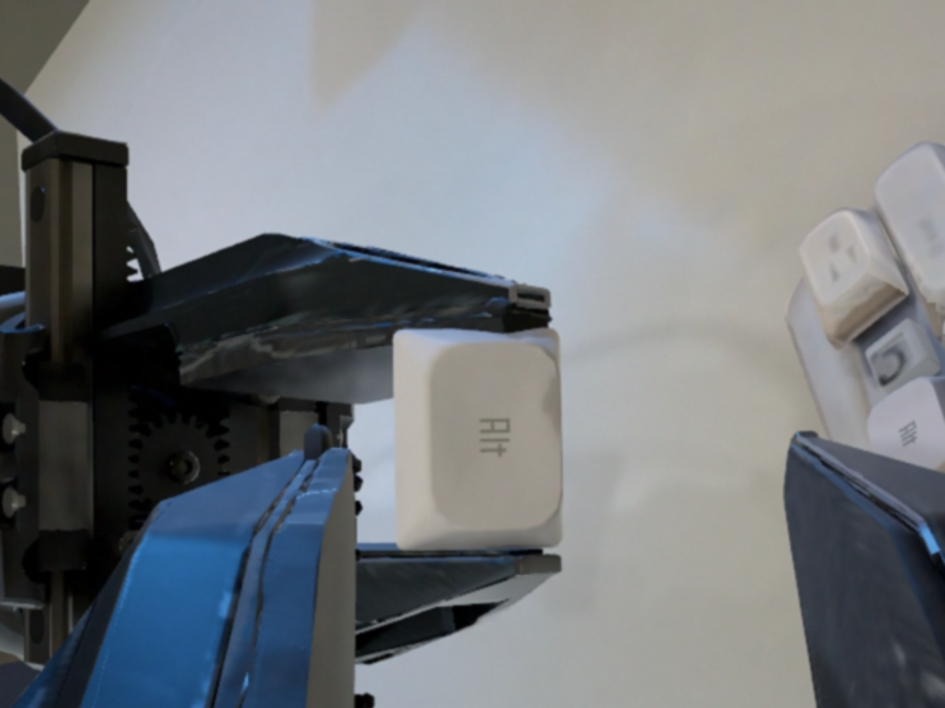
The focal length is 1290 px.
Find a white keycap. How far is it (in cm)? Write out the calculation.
Location: (508, 492)
Opposite edges: (476, 331), (480, 549)
Size in the image = √((480 − 476)² + (549 − 331)²) = 218 px
True size ≈ 2.2 cm
Distance from the camera = focal length × true size ÷ size in the image = 1290 × 2.2 ÷ 218 = 13.0 cm
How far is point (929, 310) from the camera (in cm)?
22.3
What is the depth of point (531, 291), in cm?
13.4
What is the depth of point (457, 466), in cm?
12.9
